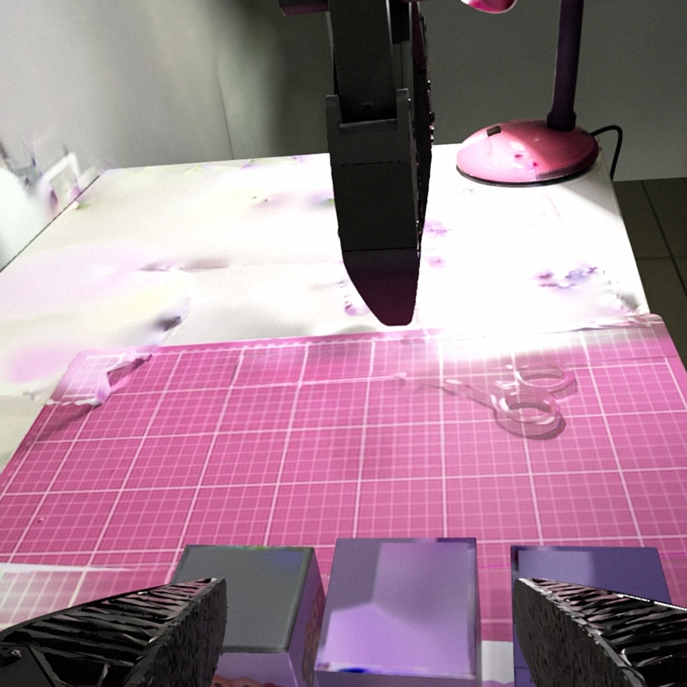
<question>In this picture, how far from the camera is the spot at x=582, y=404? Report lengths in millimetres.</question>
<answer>503 mm.</answer>
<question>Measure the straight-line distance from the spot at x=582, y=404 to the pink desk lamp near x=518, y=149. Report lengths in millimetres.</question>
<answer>375 mm.</answer>
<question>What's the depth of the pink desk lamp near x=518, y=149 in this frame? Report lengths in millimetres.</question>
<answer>796 mm.</answer>
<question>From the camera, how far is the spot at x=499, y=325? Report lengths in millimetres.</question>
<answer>589 mm.</answer>
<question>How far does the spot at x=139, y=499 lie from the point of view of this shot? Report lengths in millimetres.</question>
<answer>484 mm.</answer>
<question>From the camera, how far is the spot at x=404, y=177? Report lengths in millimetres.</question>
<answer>256 mm.</answer>
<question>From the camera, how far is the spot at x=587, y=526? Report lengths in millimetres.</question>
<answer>420 mm.</answer>
